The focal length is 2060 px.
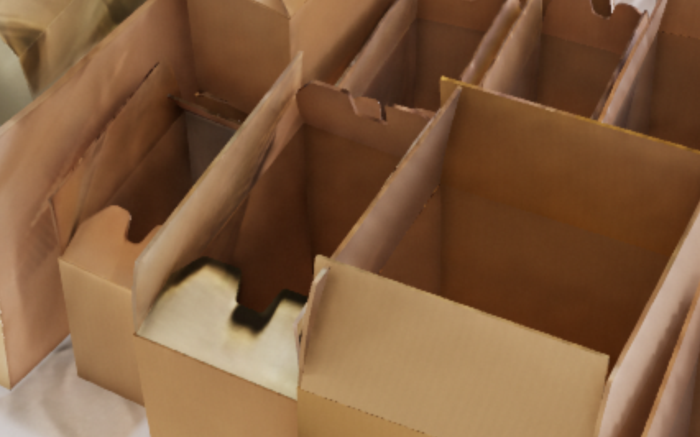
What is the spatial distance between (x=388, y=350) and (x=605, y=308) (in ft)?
0.733

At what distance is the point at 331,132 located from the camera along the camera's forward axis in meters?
1.422

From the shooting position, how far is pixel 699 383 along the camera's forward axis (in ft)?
4.227

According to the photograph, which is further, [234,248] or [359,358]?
[234,248]

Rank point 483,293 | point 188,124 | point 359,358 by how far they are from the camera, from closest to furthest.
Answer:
point 359,358
point 483,293
point 188,124

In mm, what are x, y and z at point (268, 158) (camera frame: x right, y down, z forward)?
(-55, -41, 1394)

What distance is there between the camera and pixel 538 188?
128.4 centimetres

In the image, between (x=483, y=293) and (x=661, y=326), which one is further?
(x=483, y=293)

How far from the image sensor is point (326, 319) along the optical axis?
116.3cm

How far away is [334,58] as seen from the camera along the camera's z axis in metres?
1.502

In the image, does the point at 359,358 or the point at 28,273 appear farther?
the point at 28,273

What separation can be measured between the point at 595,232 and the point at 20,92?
1.312ft

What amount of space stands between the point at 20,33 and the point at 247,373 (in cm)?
29.3

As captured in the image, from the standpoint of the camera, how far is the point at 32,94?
4.535 feet

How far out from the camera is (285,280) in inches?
58.51

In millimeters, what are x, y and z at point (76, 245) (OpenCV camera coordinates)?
(-186, 18, 1404)

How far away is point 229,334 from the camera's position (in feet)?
4.176

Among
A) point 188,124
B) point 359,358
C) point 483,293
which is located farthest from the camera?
point 188,124

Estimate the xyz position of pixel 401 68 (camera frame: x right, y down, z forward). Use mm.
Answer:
(40, -116, 1587)

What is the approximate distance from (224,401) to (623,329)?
0.263 meters

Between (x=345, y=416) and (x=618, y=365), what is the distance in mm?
185

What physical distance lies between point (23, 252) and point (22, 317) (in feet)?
0.191

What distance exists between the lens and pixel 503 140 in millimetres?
1269
